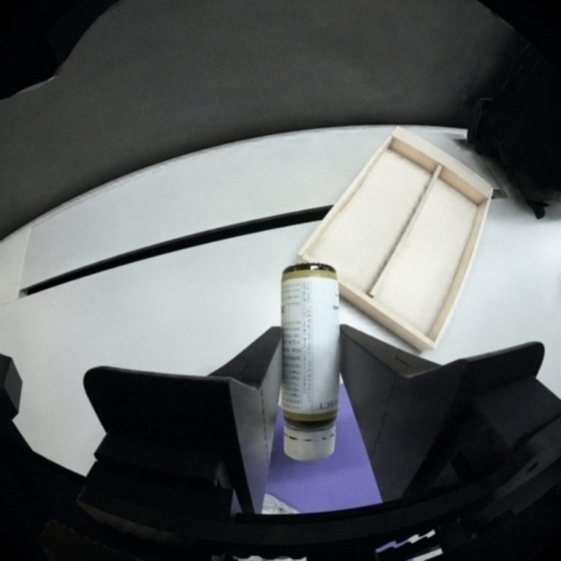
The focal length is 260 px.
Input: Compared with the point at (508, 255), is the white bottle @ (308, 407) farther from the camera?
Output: Nope.
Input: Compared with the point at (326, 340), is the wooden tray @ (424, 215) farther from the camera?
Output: Yep.
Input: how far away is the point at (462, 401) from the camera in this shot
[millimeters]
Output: 36 millimeters.
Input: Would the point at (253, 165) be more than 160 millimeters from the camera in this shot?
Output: Yep.
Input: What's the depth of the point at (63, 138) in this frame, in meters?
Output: 0.247 meters.
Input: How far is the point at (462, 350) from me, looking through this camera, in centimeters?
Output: 25.1 centimeters.
